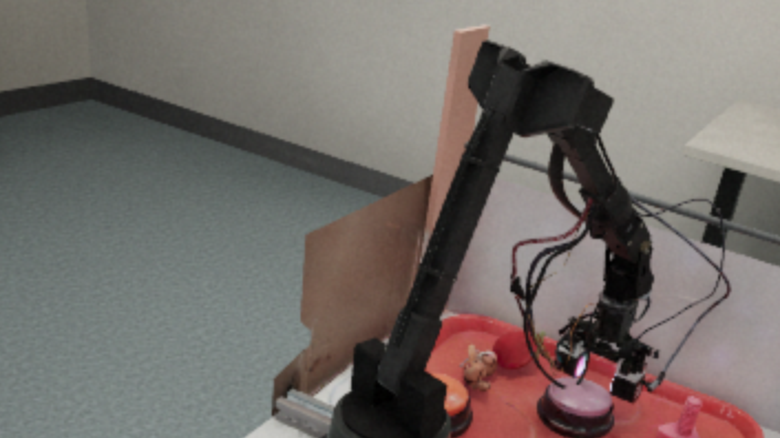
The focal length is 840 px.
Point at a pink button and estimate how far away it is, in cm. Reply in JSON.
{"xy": [586, 405], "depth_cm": 90.7}
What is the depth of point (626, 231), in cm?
83.8
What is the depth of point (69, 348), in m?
2.203
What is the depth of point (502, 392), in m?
0.973
